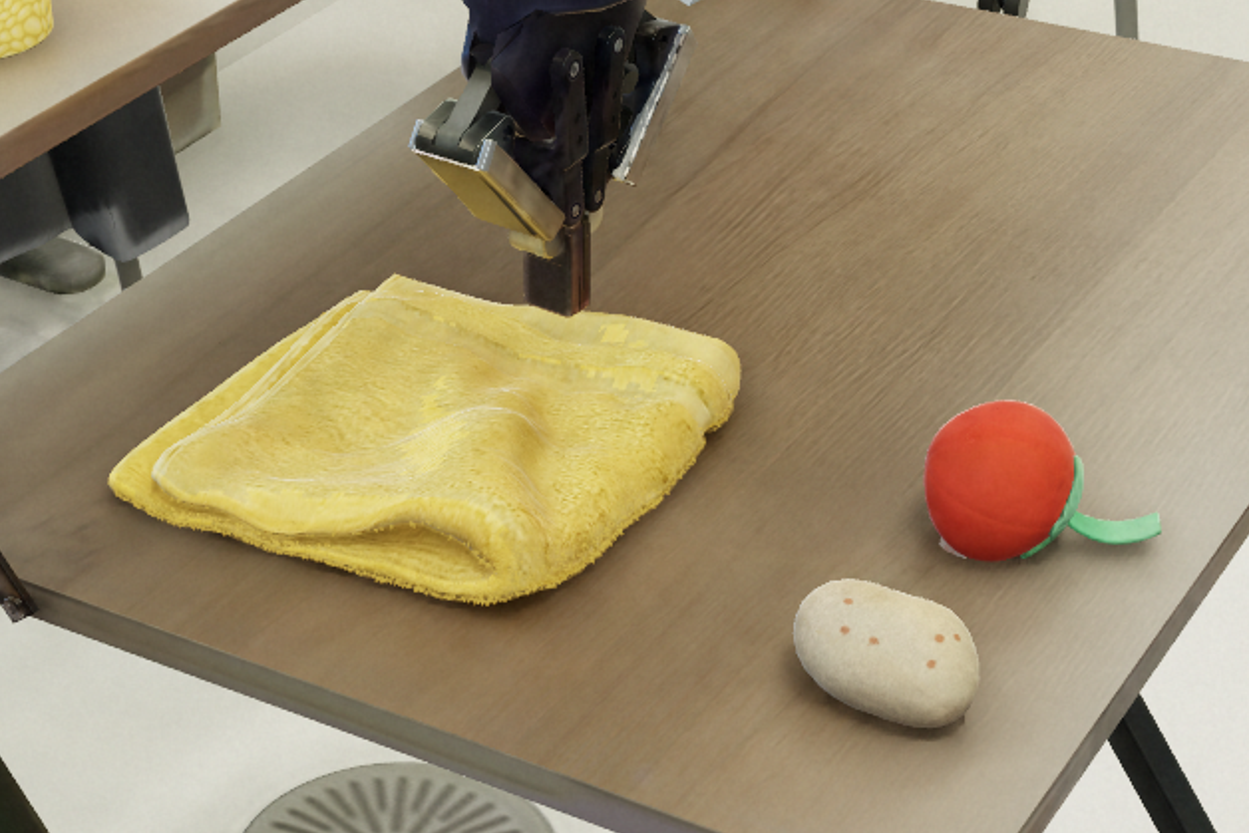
Based on the photo, the length of the beige potato is estimated at 6.1 cm.
Seen from the camera, the yellow towel lies at a depth of 94.0 cm.
Width-wise, the beige potato comes in at 3.9 cm.
